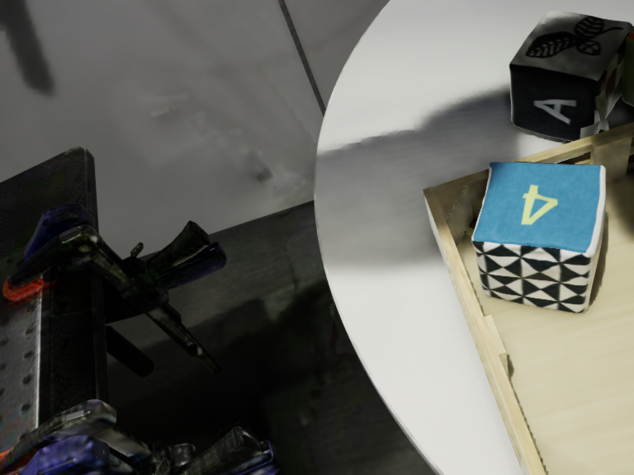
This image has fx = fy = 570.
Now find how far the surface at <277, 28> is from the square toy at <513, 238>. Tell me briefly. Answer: About 93.8 cm apart.
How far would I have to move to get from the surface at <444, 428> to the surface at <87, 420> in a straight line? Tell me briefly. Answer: Around 25.1 cm.
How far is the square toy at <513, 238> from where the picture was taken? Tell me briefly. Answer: Around 38.9 cm.
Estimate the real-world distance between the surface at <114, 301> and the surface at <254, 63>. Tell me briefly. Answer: Roughly 80.6 cm.
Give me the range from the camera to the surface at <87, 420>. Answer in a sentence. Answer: It's 39.3 cm away.
